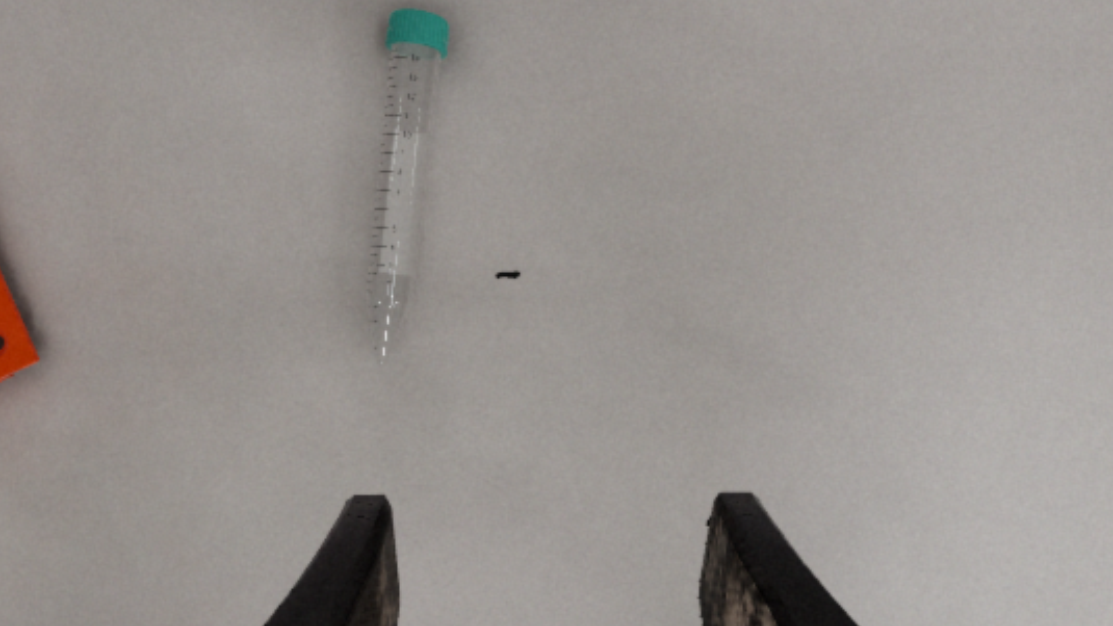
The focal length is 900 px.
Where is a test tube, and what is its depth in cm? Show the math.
Position in the image: (415, 73)
Edge pixels: (380, 368), (416, 44)
Apparent size = √((416 - 380)² + (368 - 44)²) = 326 px
Real size ≈ 10.9 cm
Distance = focal length · real size / apparent size = 900 · 10.9 / 326 = 30.1 cm
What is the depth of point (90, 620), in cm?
34.9
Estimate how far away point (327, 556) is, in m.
0.12
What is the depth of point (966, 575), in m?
0.31
